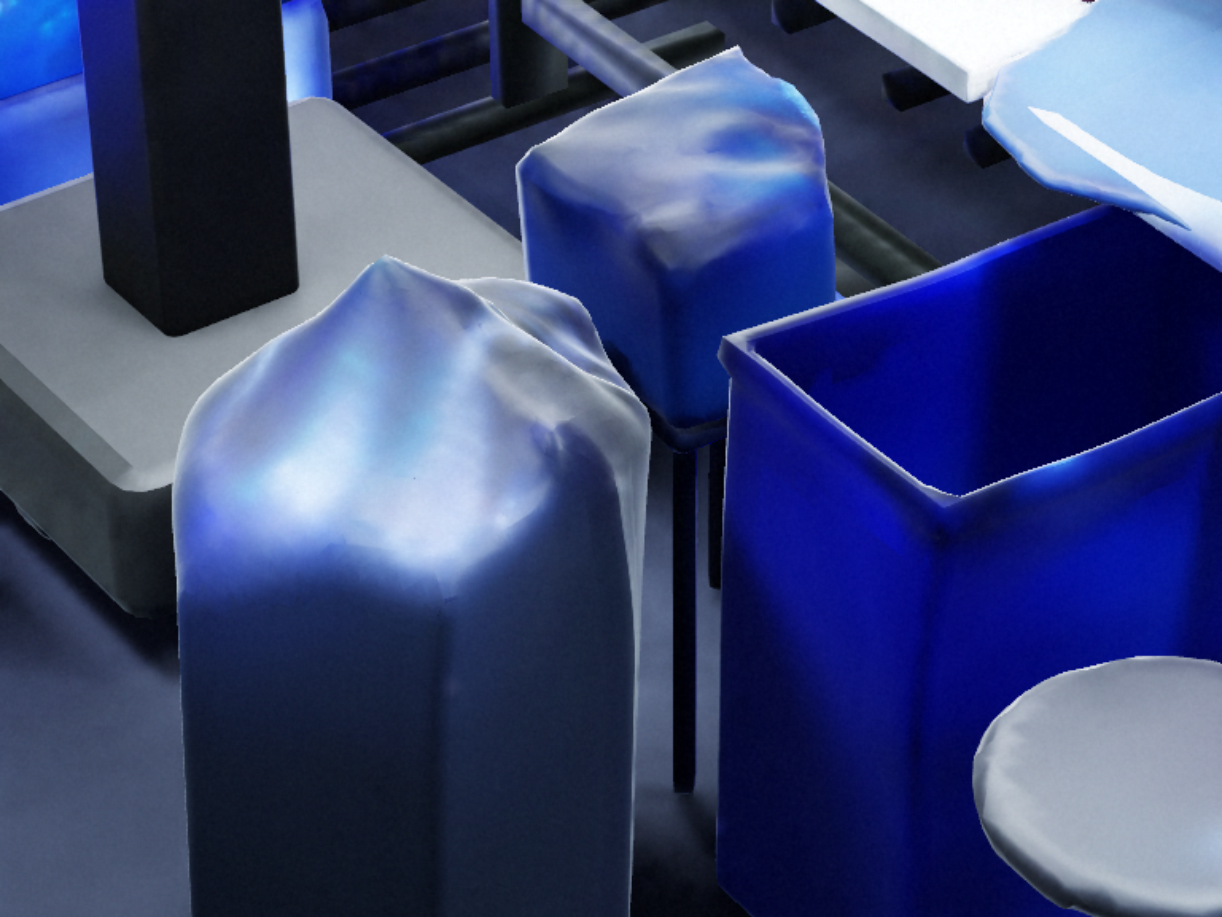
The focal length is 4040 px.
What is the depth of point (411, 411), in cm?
338.8
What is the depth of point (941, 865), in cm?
351.9
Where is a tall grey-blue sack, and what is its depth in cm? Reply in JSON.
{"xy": [502, 505], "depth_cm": 330.6}
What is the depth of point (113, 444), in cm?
404.3
